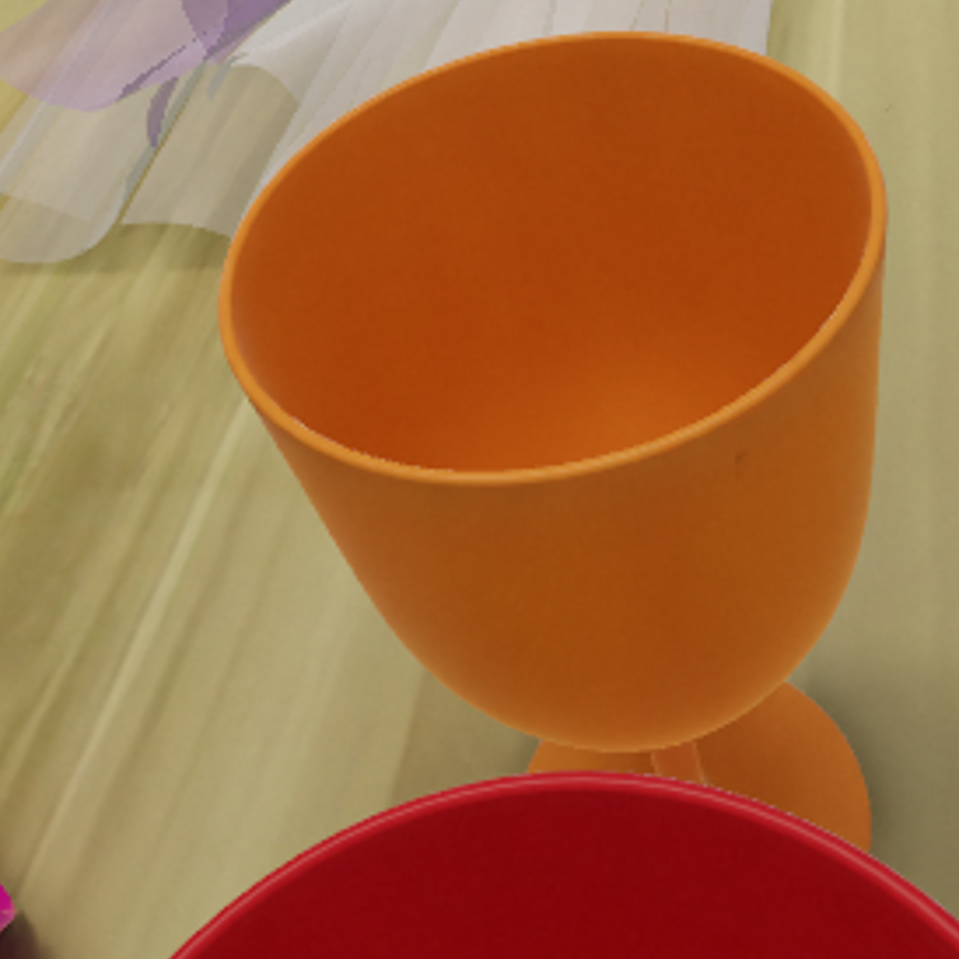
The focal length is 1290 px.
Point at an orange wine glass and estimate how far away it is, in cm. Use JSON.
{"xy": [642, 435], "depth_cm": 23.1}
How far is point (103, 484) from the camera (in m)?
0.380
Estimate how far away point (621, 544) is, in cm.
13.9
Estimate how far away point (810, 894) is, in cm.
10.5
